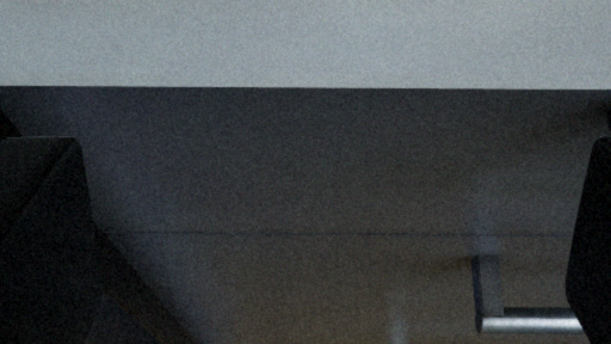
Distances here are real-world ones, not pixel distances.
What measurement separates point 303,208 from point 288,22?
0.157 meters

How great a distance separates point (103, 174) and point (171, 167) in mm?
26

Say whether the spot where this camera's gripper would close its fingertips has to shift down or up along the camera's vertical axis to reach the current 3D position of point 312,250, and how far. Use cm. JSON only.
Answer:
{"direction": "down", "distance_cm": 3.5}

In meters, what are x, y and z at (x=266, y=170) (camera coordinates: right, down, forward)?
(-0.014, -0.001, 0.236)

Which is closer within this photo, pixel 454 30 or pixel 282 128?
pixel 454 30

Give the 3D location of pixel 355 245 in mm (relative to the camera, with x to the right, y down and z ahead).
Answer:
(23, 35, 321)

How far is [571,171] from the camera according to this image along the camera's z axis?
236 mm

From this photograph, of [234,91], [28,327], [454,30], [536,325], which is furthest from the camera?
[536,325]

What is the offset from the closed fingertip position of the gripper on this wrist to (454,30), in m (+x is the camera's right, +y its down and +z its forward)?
(0.024, -0.029, 0.040)

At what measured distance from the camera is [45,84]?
14.3cm

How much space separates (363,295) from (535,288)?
102mm

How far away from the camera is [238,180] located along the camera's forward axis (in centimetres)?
24.5

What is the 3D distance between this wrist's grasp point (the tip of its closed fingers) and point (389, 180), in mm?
164

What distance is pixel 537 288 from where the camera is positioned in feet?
1.312

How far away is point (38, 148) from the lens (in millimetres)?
68

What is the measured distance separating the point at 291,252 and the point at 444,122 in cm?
14.9

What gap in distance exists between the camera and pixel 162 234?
1.005 ft

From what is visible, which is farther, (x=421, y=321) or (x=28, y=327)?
(x=421, y=321)

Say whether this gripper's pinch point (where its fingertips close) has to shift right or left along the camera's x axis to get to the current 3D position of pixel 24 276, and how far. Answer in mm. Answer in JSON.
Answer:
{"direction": "left", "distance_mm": 28}

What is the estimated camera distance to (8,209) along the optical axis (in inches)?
2.28

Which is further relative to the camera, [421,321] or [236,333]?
[236,333]

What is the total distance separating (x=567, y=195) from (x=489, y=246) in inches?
2.80

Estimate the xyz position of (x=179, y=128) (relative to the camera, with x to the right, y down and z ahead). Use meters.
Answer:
(-0.038, -0.013, 0.207)

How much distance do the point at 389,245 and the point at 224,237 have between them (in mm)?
78

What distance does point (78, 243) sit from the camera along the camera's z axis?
7.2 centimetres

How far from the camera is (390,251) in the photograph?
0.330 meters

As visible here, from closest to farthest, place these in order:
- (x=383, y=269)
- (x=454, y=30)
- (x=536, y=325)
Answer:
(x=454, y=30)
(x=536, y=325)
(x=383, y=269)
